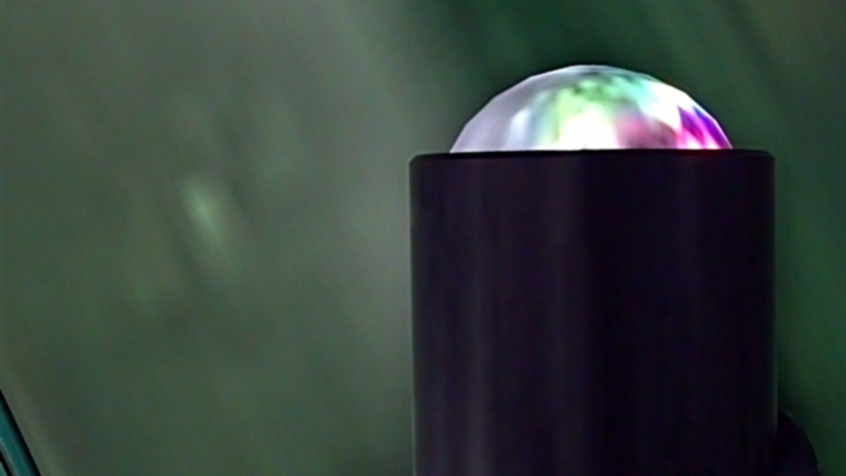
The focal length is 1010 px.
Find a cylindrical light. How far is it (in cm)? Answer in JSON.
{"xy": [569, 382], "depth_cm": 10.3}
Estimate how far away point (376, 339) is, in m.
0.152
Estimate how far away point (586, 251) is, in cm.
10.2
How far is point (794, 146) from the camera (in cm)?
14.1
